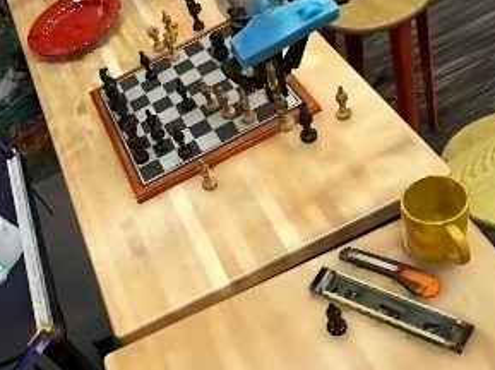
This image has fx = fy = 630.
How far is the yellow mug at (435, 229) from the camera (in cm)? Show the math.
Physical size ≈ 12.5 cm
Edge pixels: (434, 174), (436, 263)
Size in the image = √((436 − 434)² + (263 − 174)²) = 89 px
Depth = focal length × physical size / size in the image = 630 × 12.5 / 89 = 88.5 cm
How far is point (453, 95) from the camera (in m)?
2.35
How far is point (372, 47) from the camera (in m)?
2.64
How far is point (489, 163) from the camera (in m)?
1.33
